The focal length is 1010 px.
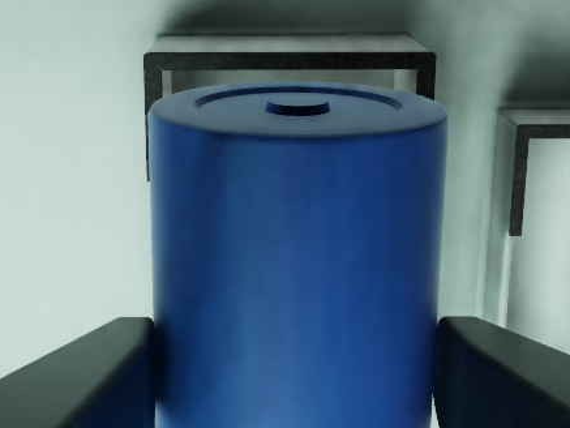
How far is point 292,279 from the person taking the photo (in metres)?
0.098

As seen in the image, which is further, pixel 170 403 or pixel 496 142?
pixel 496 142

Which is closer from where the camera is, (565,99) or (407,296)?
(407,296)

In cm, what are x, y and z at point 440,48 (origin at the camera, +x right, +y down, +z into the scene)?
(2.4, -2.5, 15.5)

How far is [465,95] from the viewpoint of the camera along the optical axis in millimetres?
157

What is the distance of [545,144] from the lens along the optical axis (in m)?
0.160

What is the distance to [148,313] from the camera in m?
0.165

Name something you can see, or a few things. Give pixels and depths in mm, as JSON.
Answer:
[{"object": "large blue cylinder", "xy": [346, 350], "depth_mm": 101}]

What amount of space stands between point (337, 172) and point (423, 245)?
1.4 centimetres

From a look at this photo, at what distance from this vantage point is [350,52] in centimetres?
13.4

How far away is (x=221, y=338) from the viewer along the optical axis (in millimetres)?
102

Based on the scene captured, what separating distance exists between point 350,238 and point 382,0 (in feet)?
0.213

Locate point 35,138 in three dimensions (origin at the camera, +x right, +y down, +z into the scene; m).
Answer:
(-0.039, -0.012, 0.156)

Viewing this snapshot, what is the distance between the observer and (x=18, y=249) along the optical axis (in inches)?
6.34

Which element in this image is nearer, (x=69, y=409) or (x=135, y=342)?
(x=69, y=409)

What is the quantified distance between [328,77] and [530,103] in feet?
0.104

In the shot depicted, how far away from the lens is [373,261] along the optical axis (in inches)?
3.93
